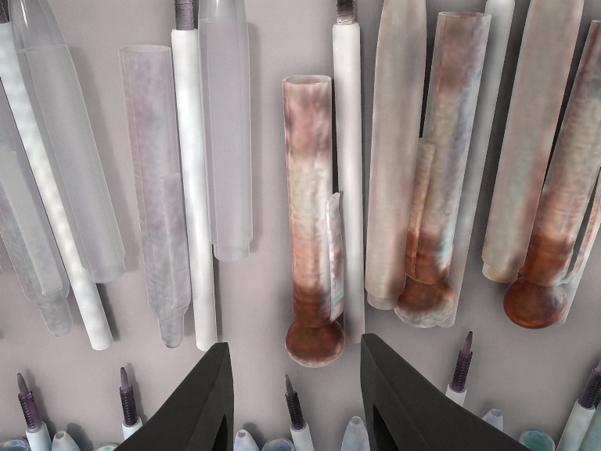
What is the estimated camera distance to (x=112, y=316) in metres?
0.150

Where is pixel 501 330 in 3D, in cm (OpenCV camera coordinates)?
(6.2, 3.2, 16.0)

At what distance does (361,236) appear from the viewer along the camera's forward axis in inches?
5.36

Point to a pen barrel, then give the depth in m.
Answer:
[55,96], 0.109 m

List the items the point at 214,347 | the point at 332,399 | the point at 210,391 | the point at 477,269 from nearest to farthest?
the point at 210,391 → the point at 214,347 → the point at 477,269 → the point at 332,399

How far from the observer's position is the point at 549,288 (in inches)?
5.51

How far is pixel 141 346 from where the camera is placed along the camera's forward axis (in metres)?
0.156

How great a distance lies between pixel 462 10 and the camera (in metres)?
0.116

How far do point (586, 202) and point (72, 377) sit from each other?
0.154 metres

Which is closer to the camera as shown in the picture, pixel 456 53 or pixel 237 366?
pixel 456 53

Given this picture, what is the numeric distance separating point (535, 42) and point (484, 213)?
4.6 cm

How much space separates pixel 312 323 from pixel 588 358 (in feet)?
0.312

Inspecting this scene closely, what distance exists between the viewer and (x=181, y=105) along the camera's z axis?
0.383ft

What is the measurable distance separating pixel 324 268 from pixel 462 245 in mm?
37

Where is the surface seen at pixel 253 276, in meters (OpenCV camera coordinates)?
(-0.013, 0.014, 0.146)

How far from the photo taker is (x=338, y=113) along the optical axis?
0.120 metres

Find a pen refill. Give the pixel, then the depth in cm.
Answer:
[353,290], 14.2 cm

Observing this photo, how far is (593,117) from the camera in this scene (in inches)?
4.63

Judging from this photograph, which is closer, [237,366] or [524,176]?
[524,176]
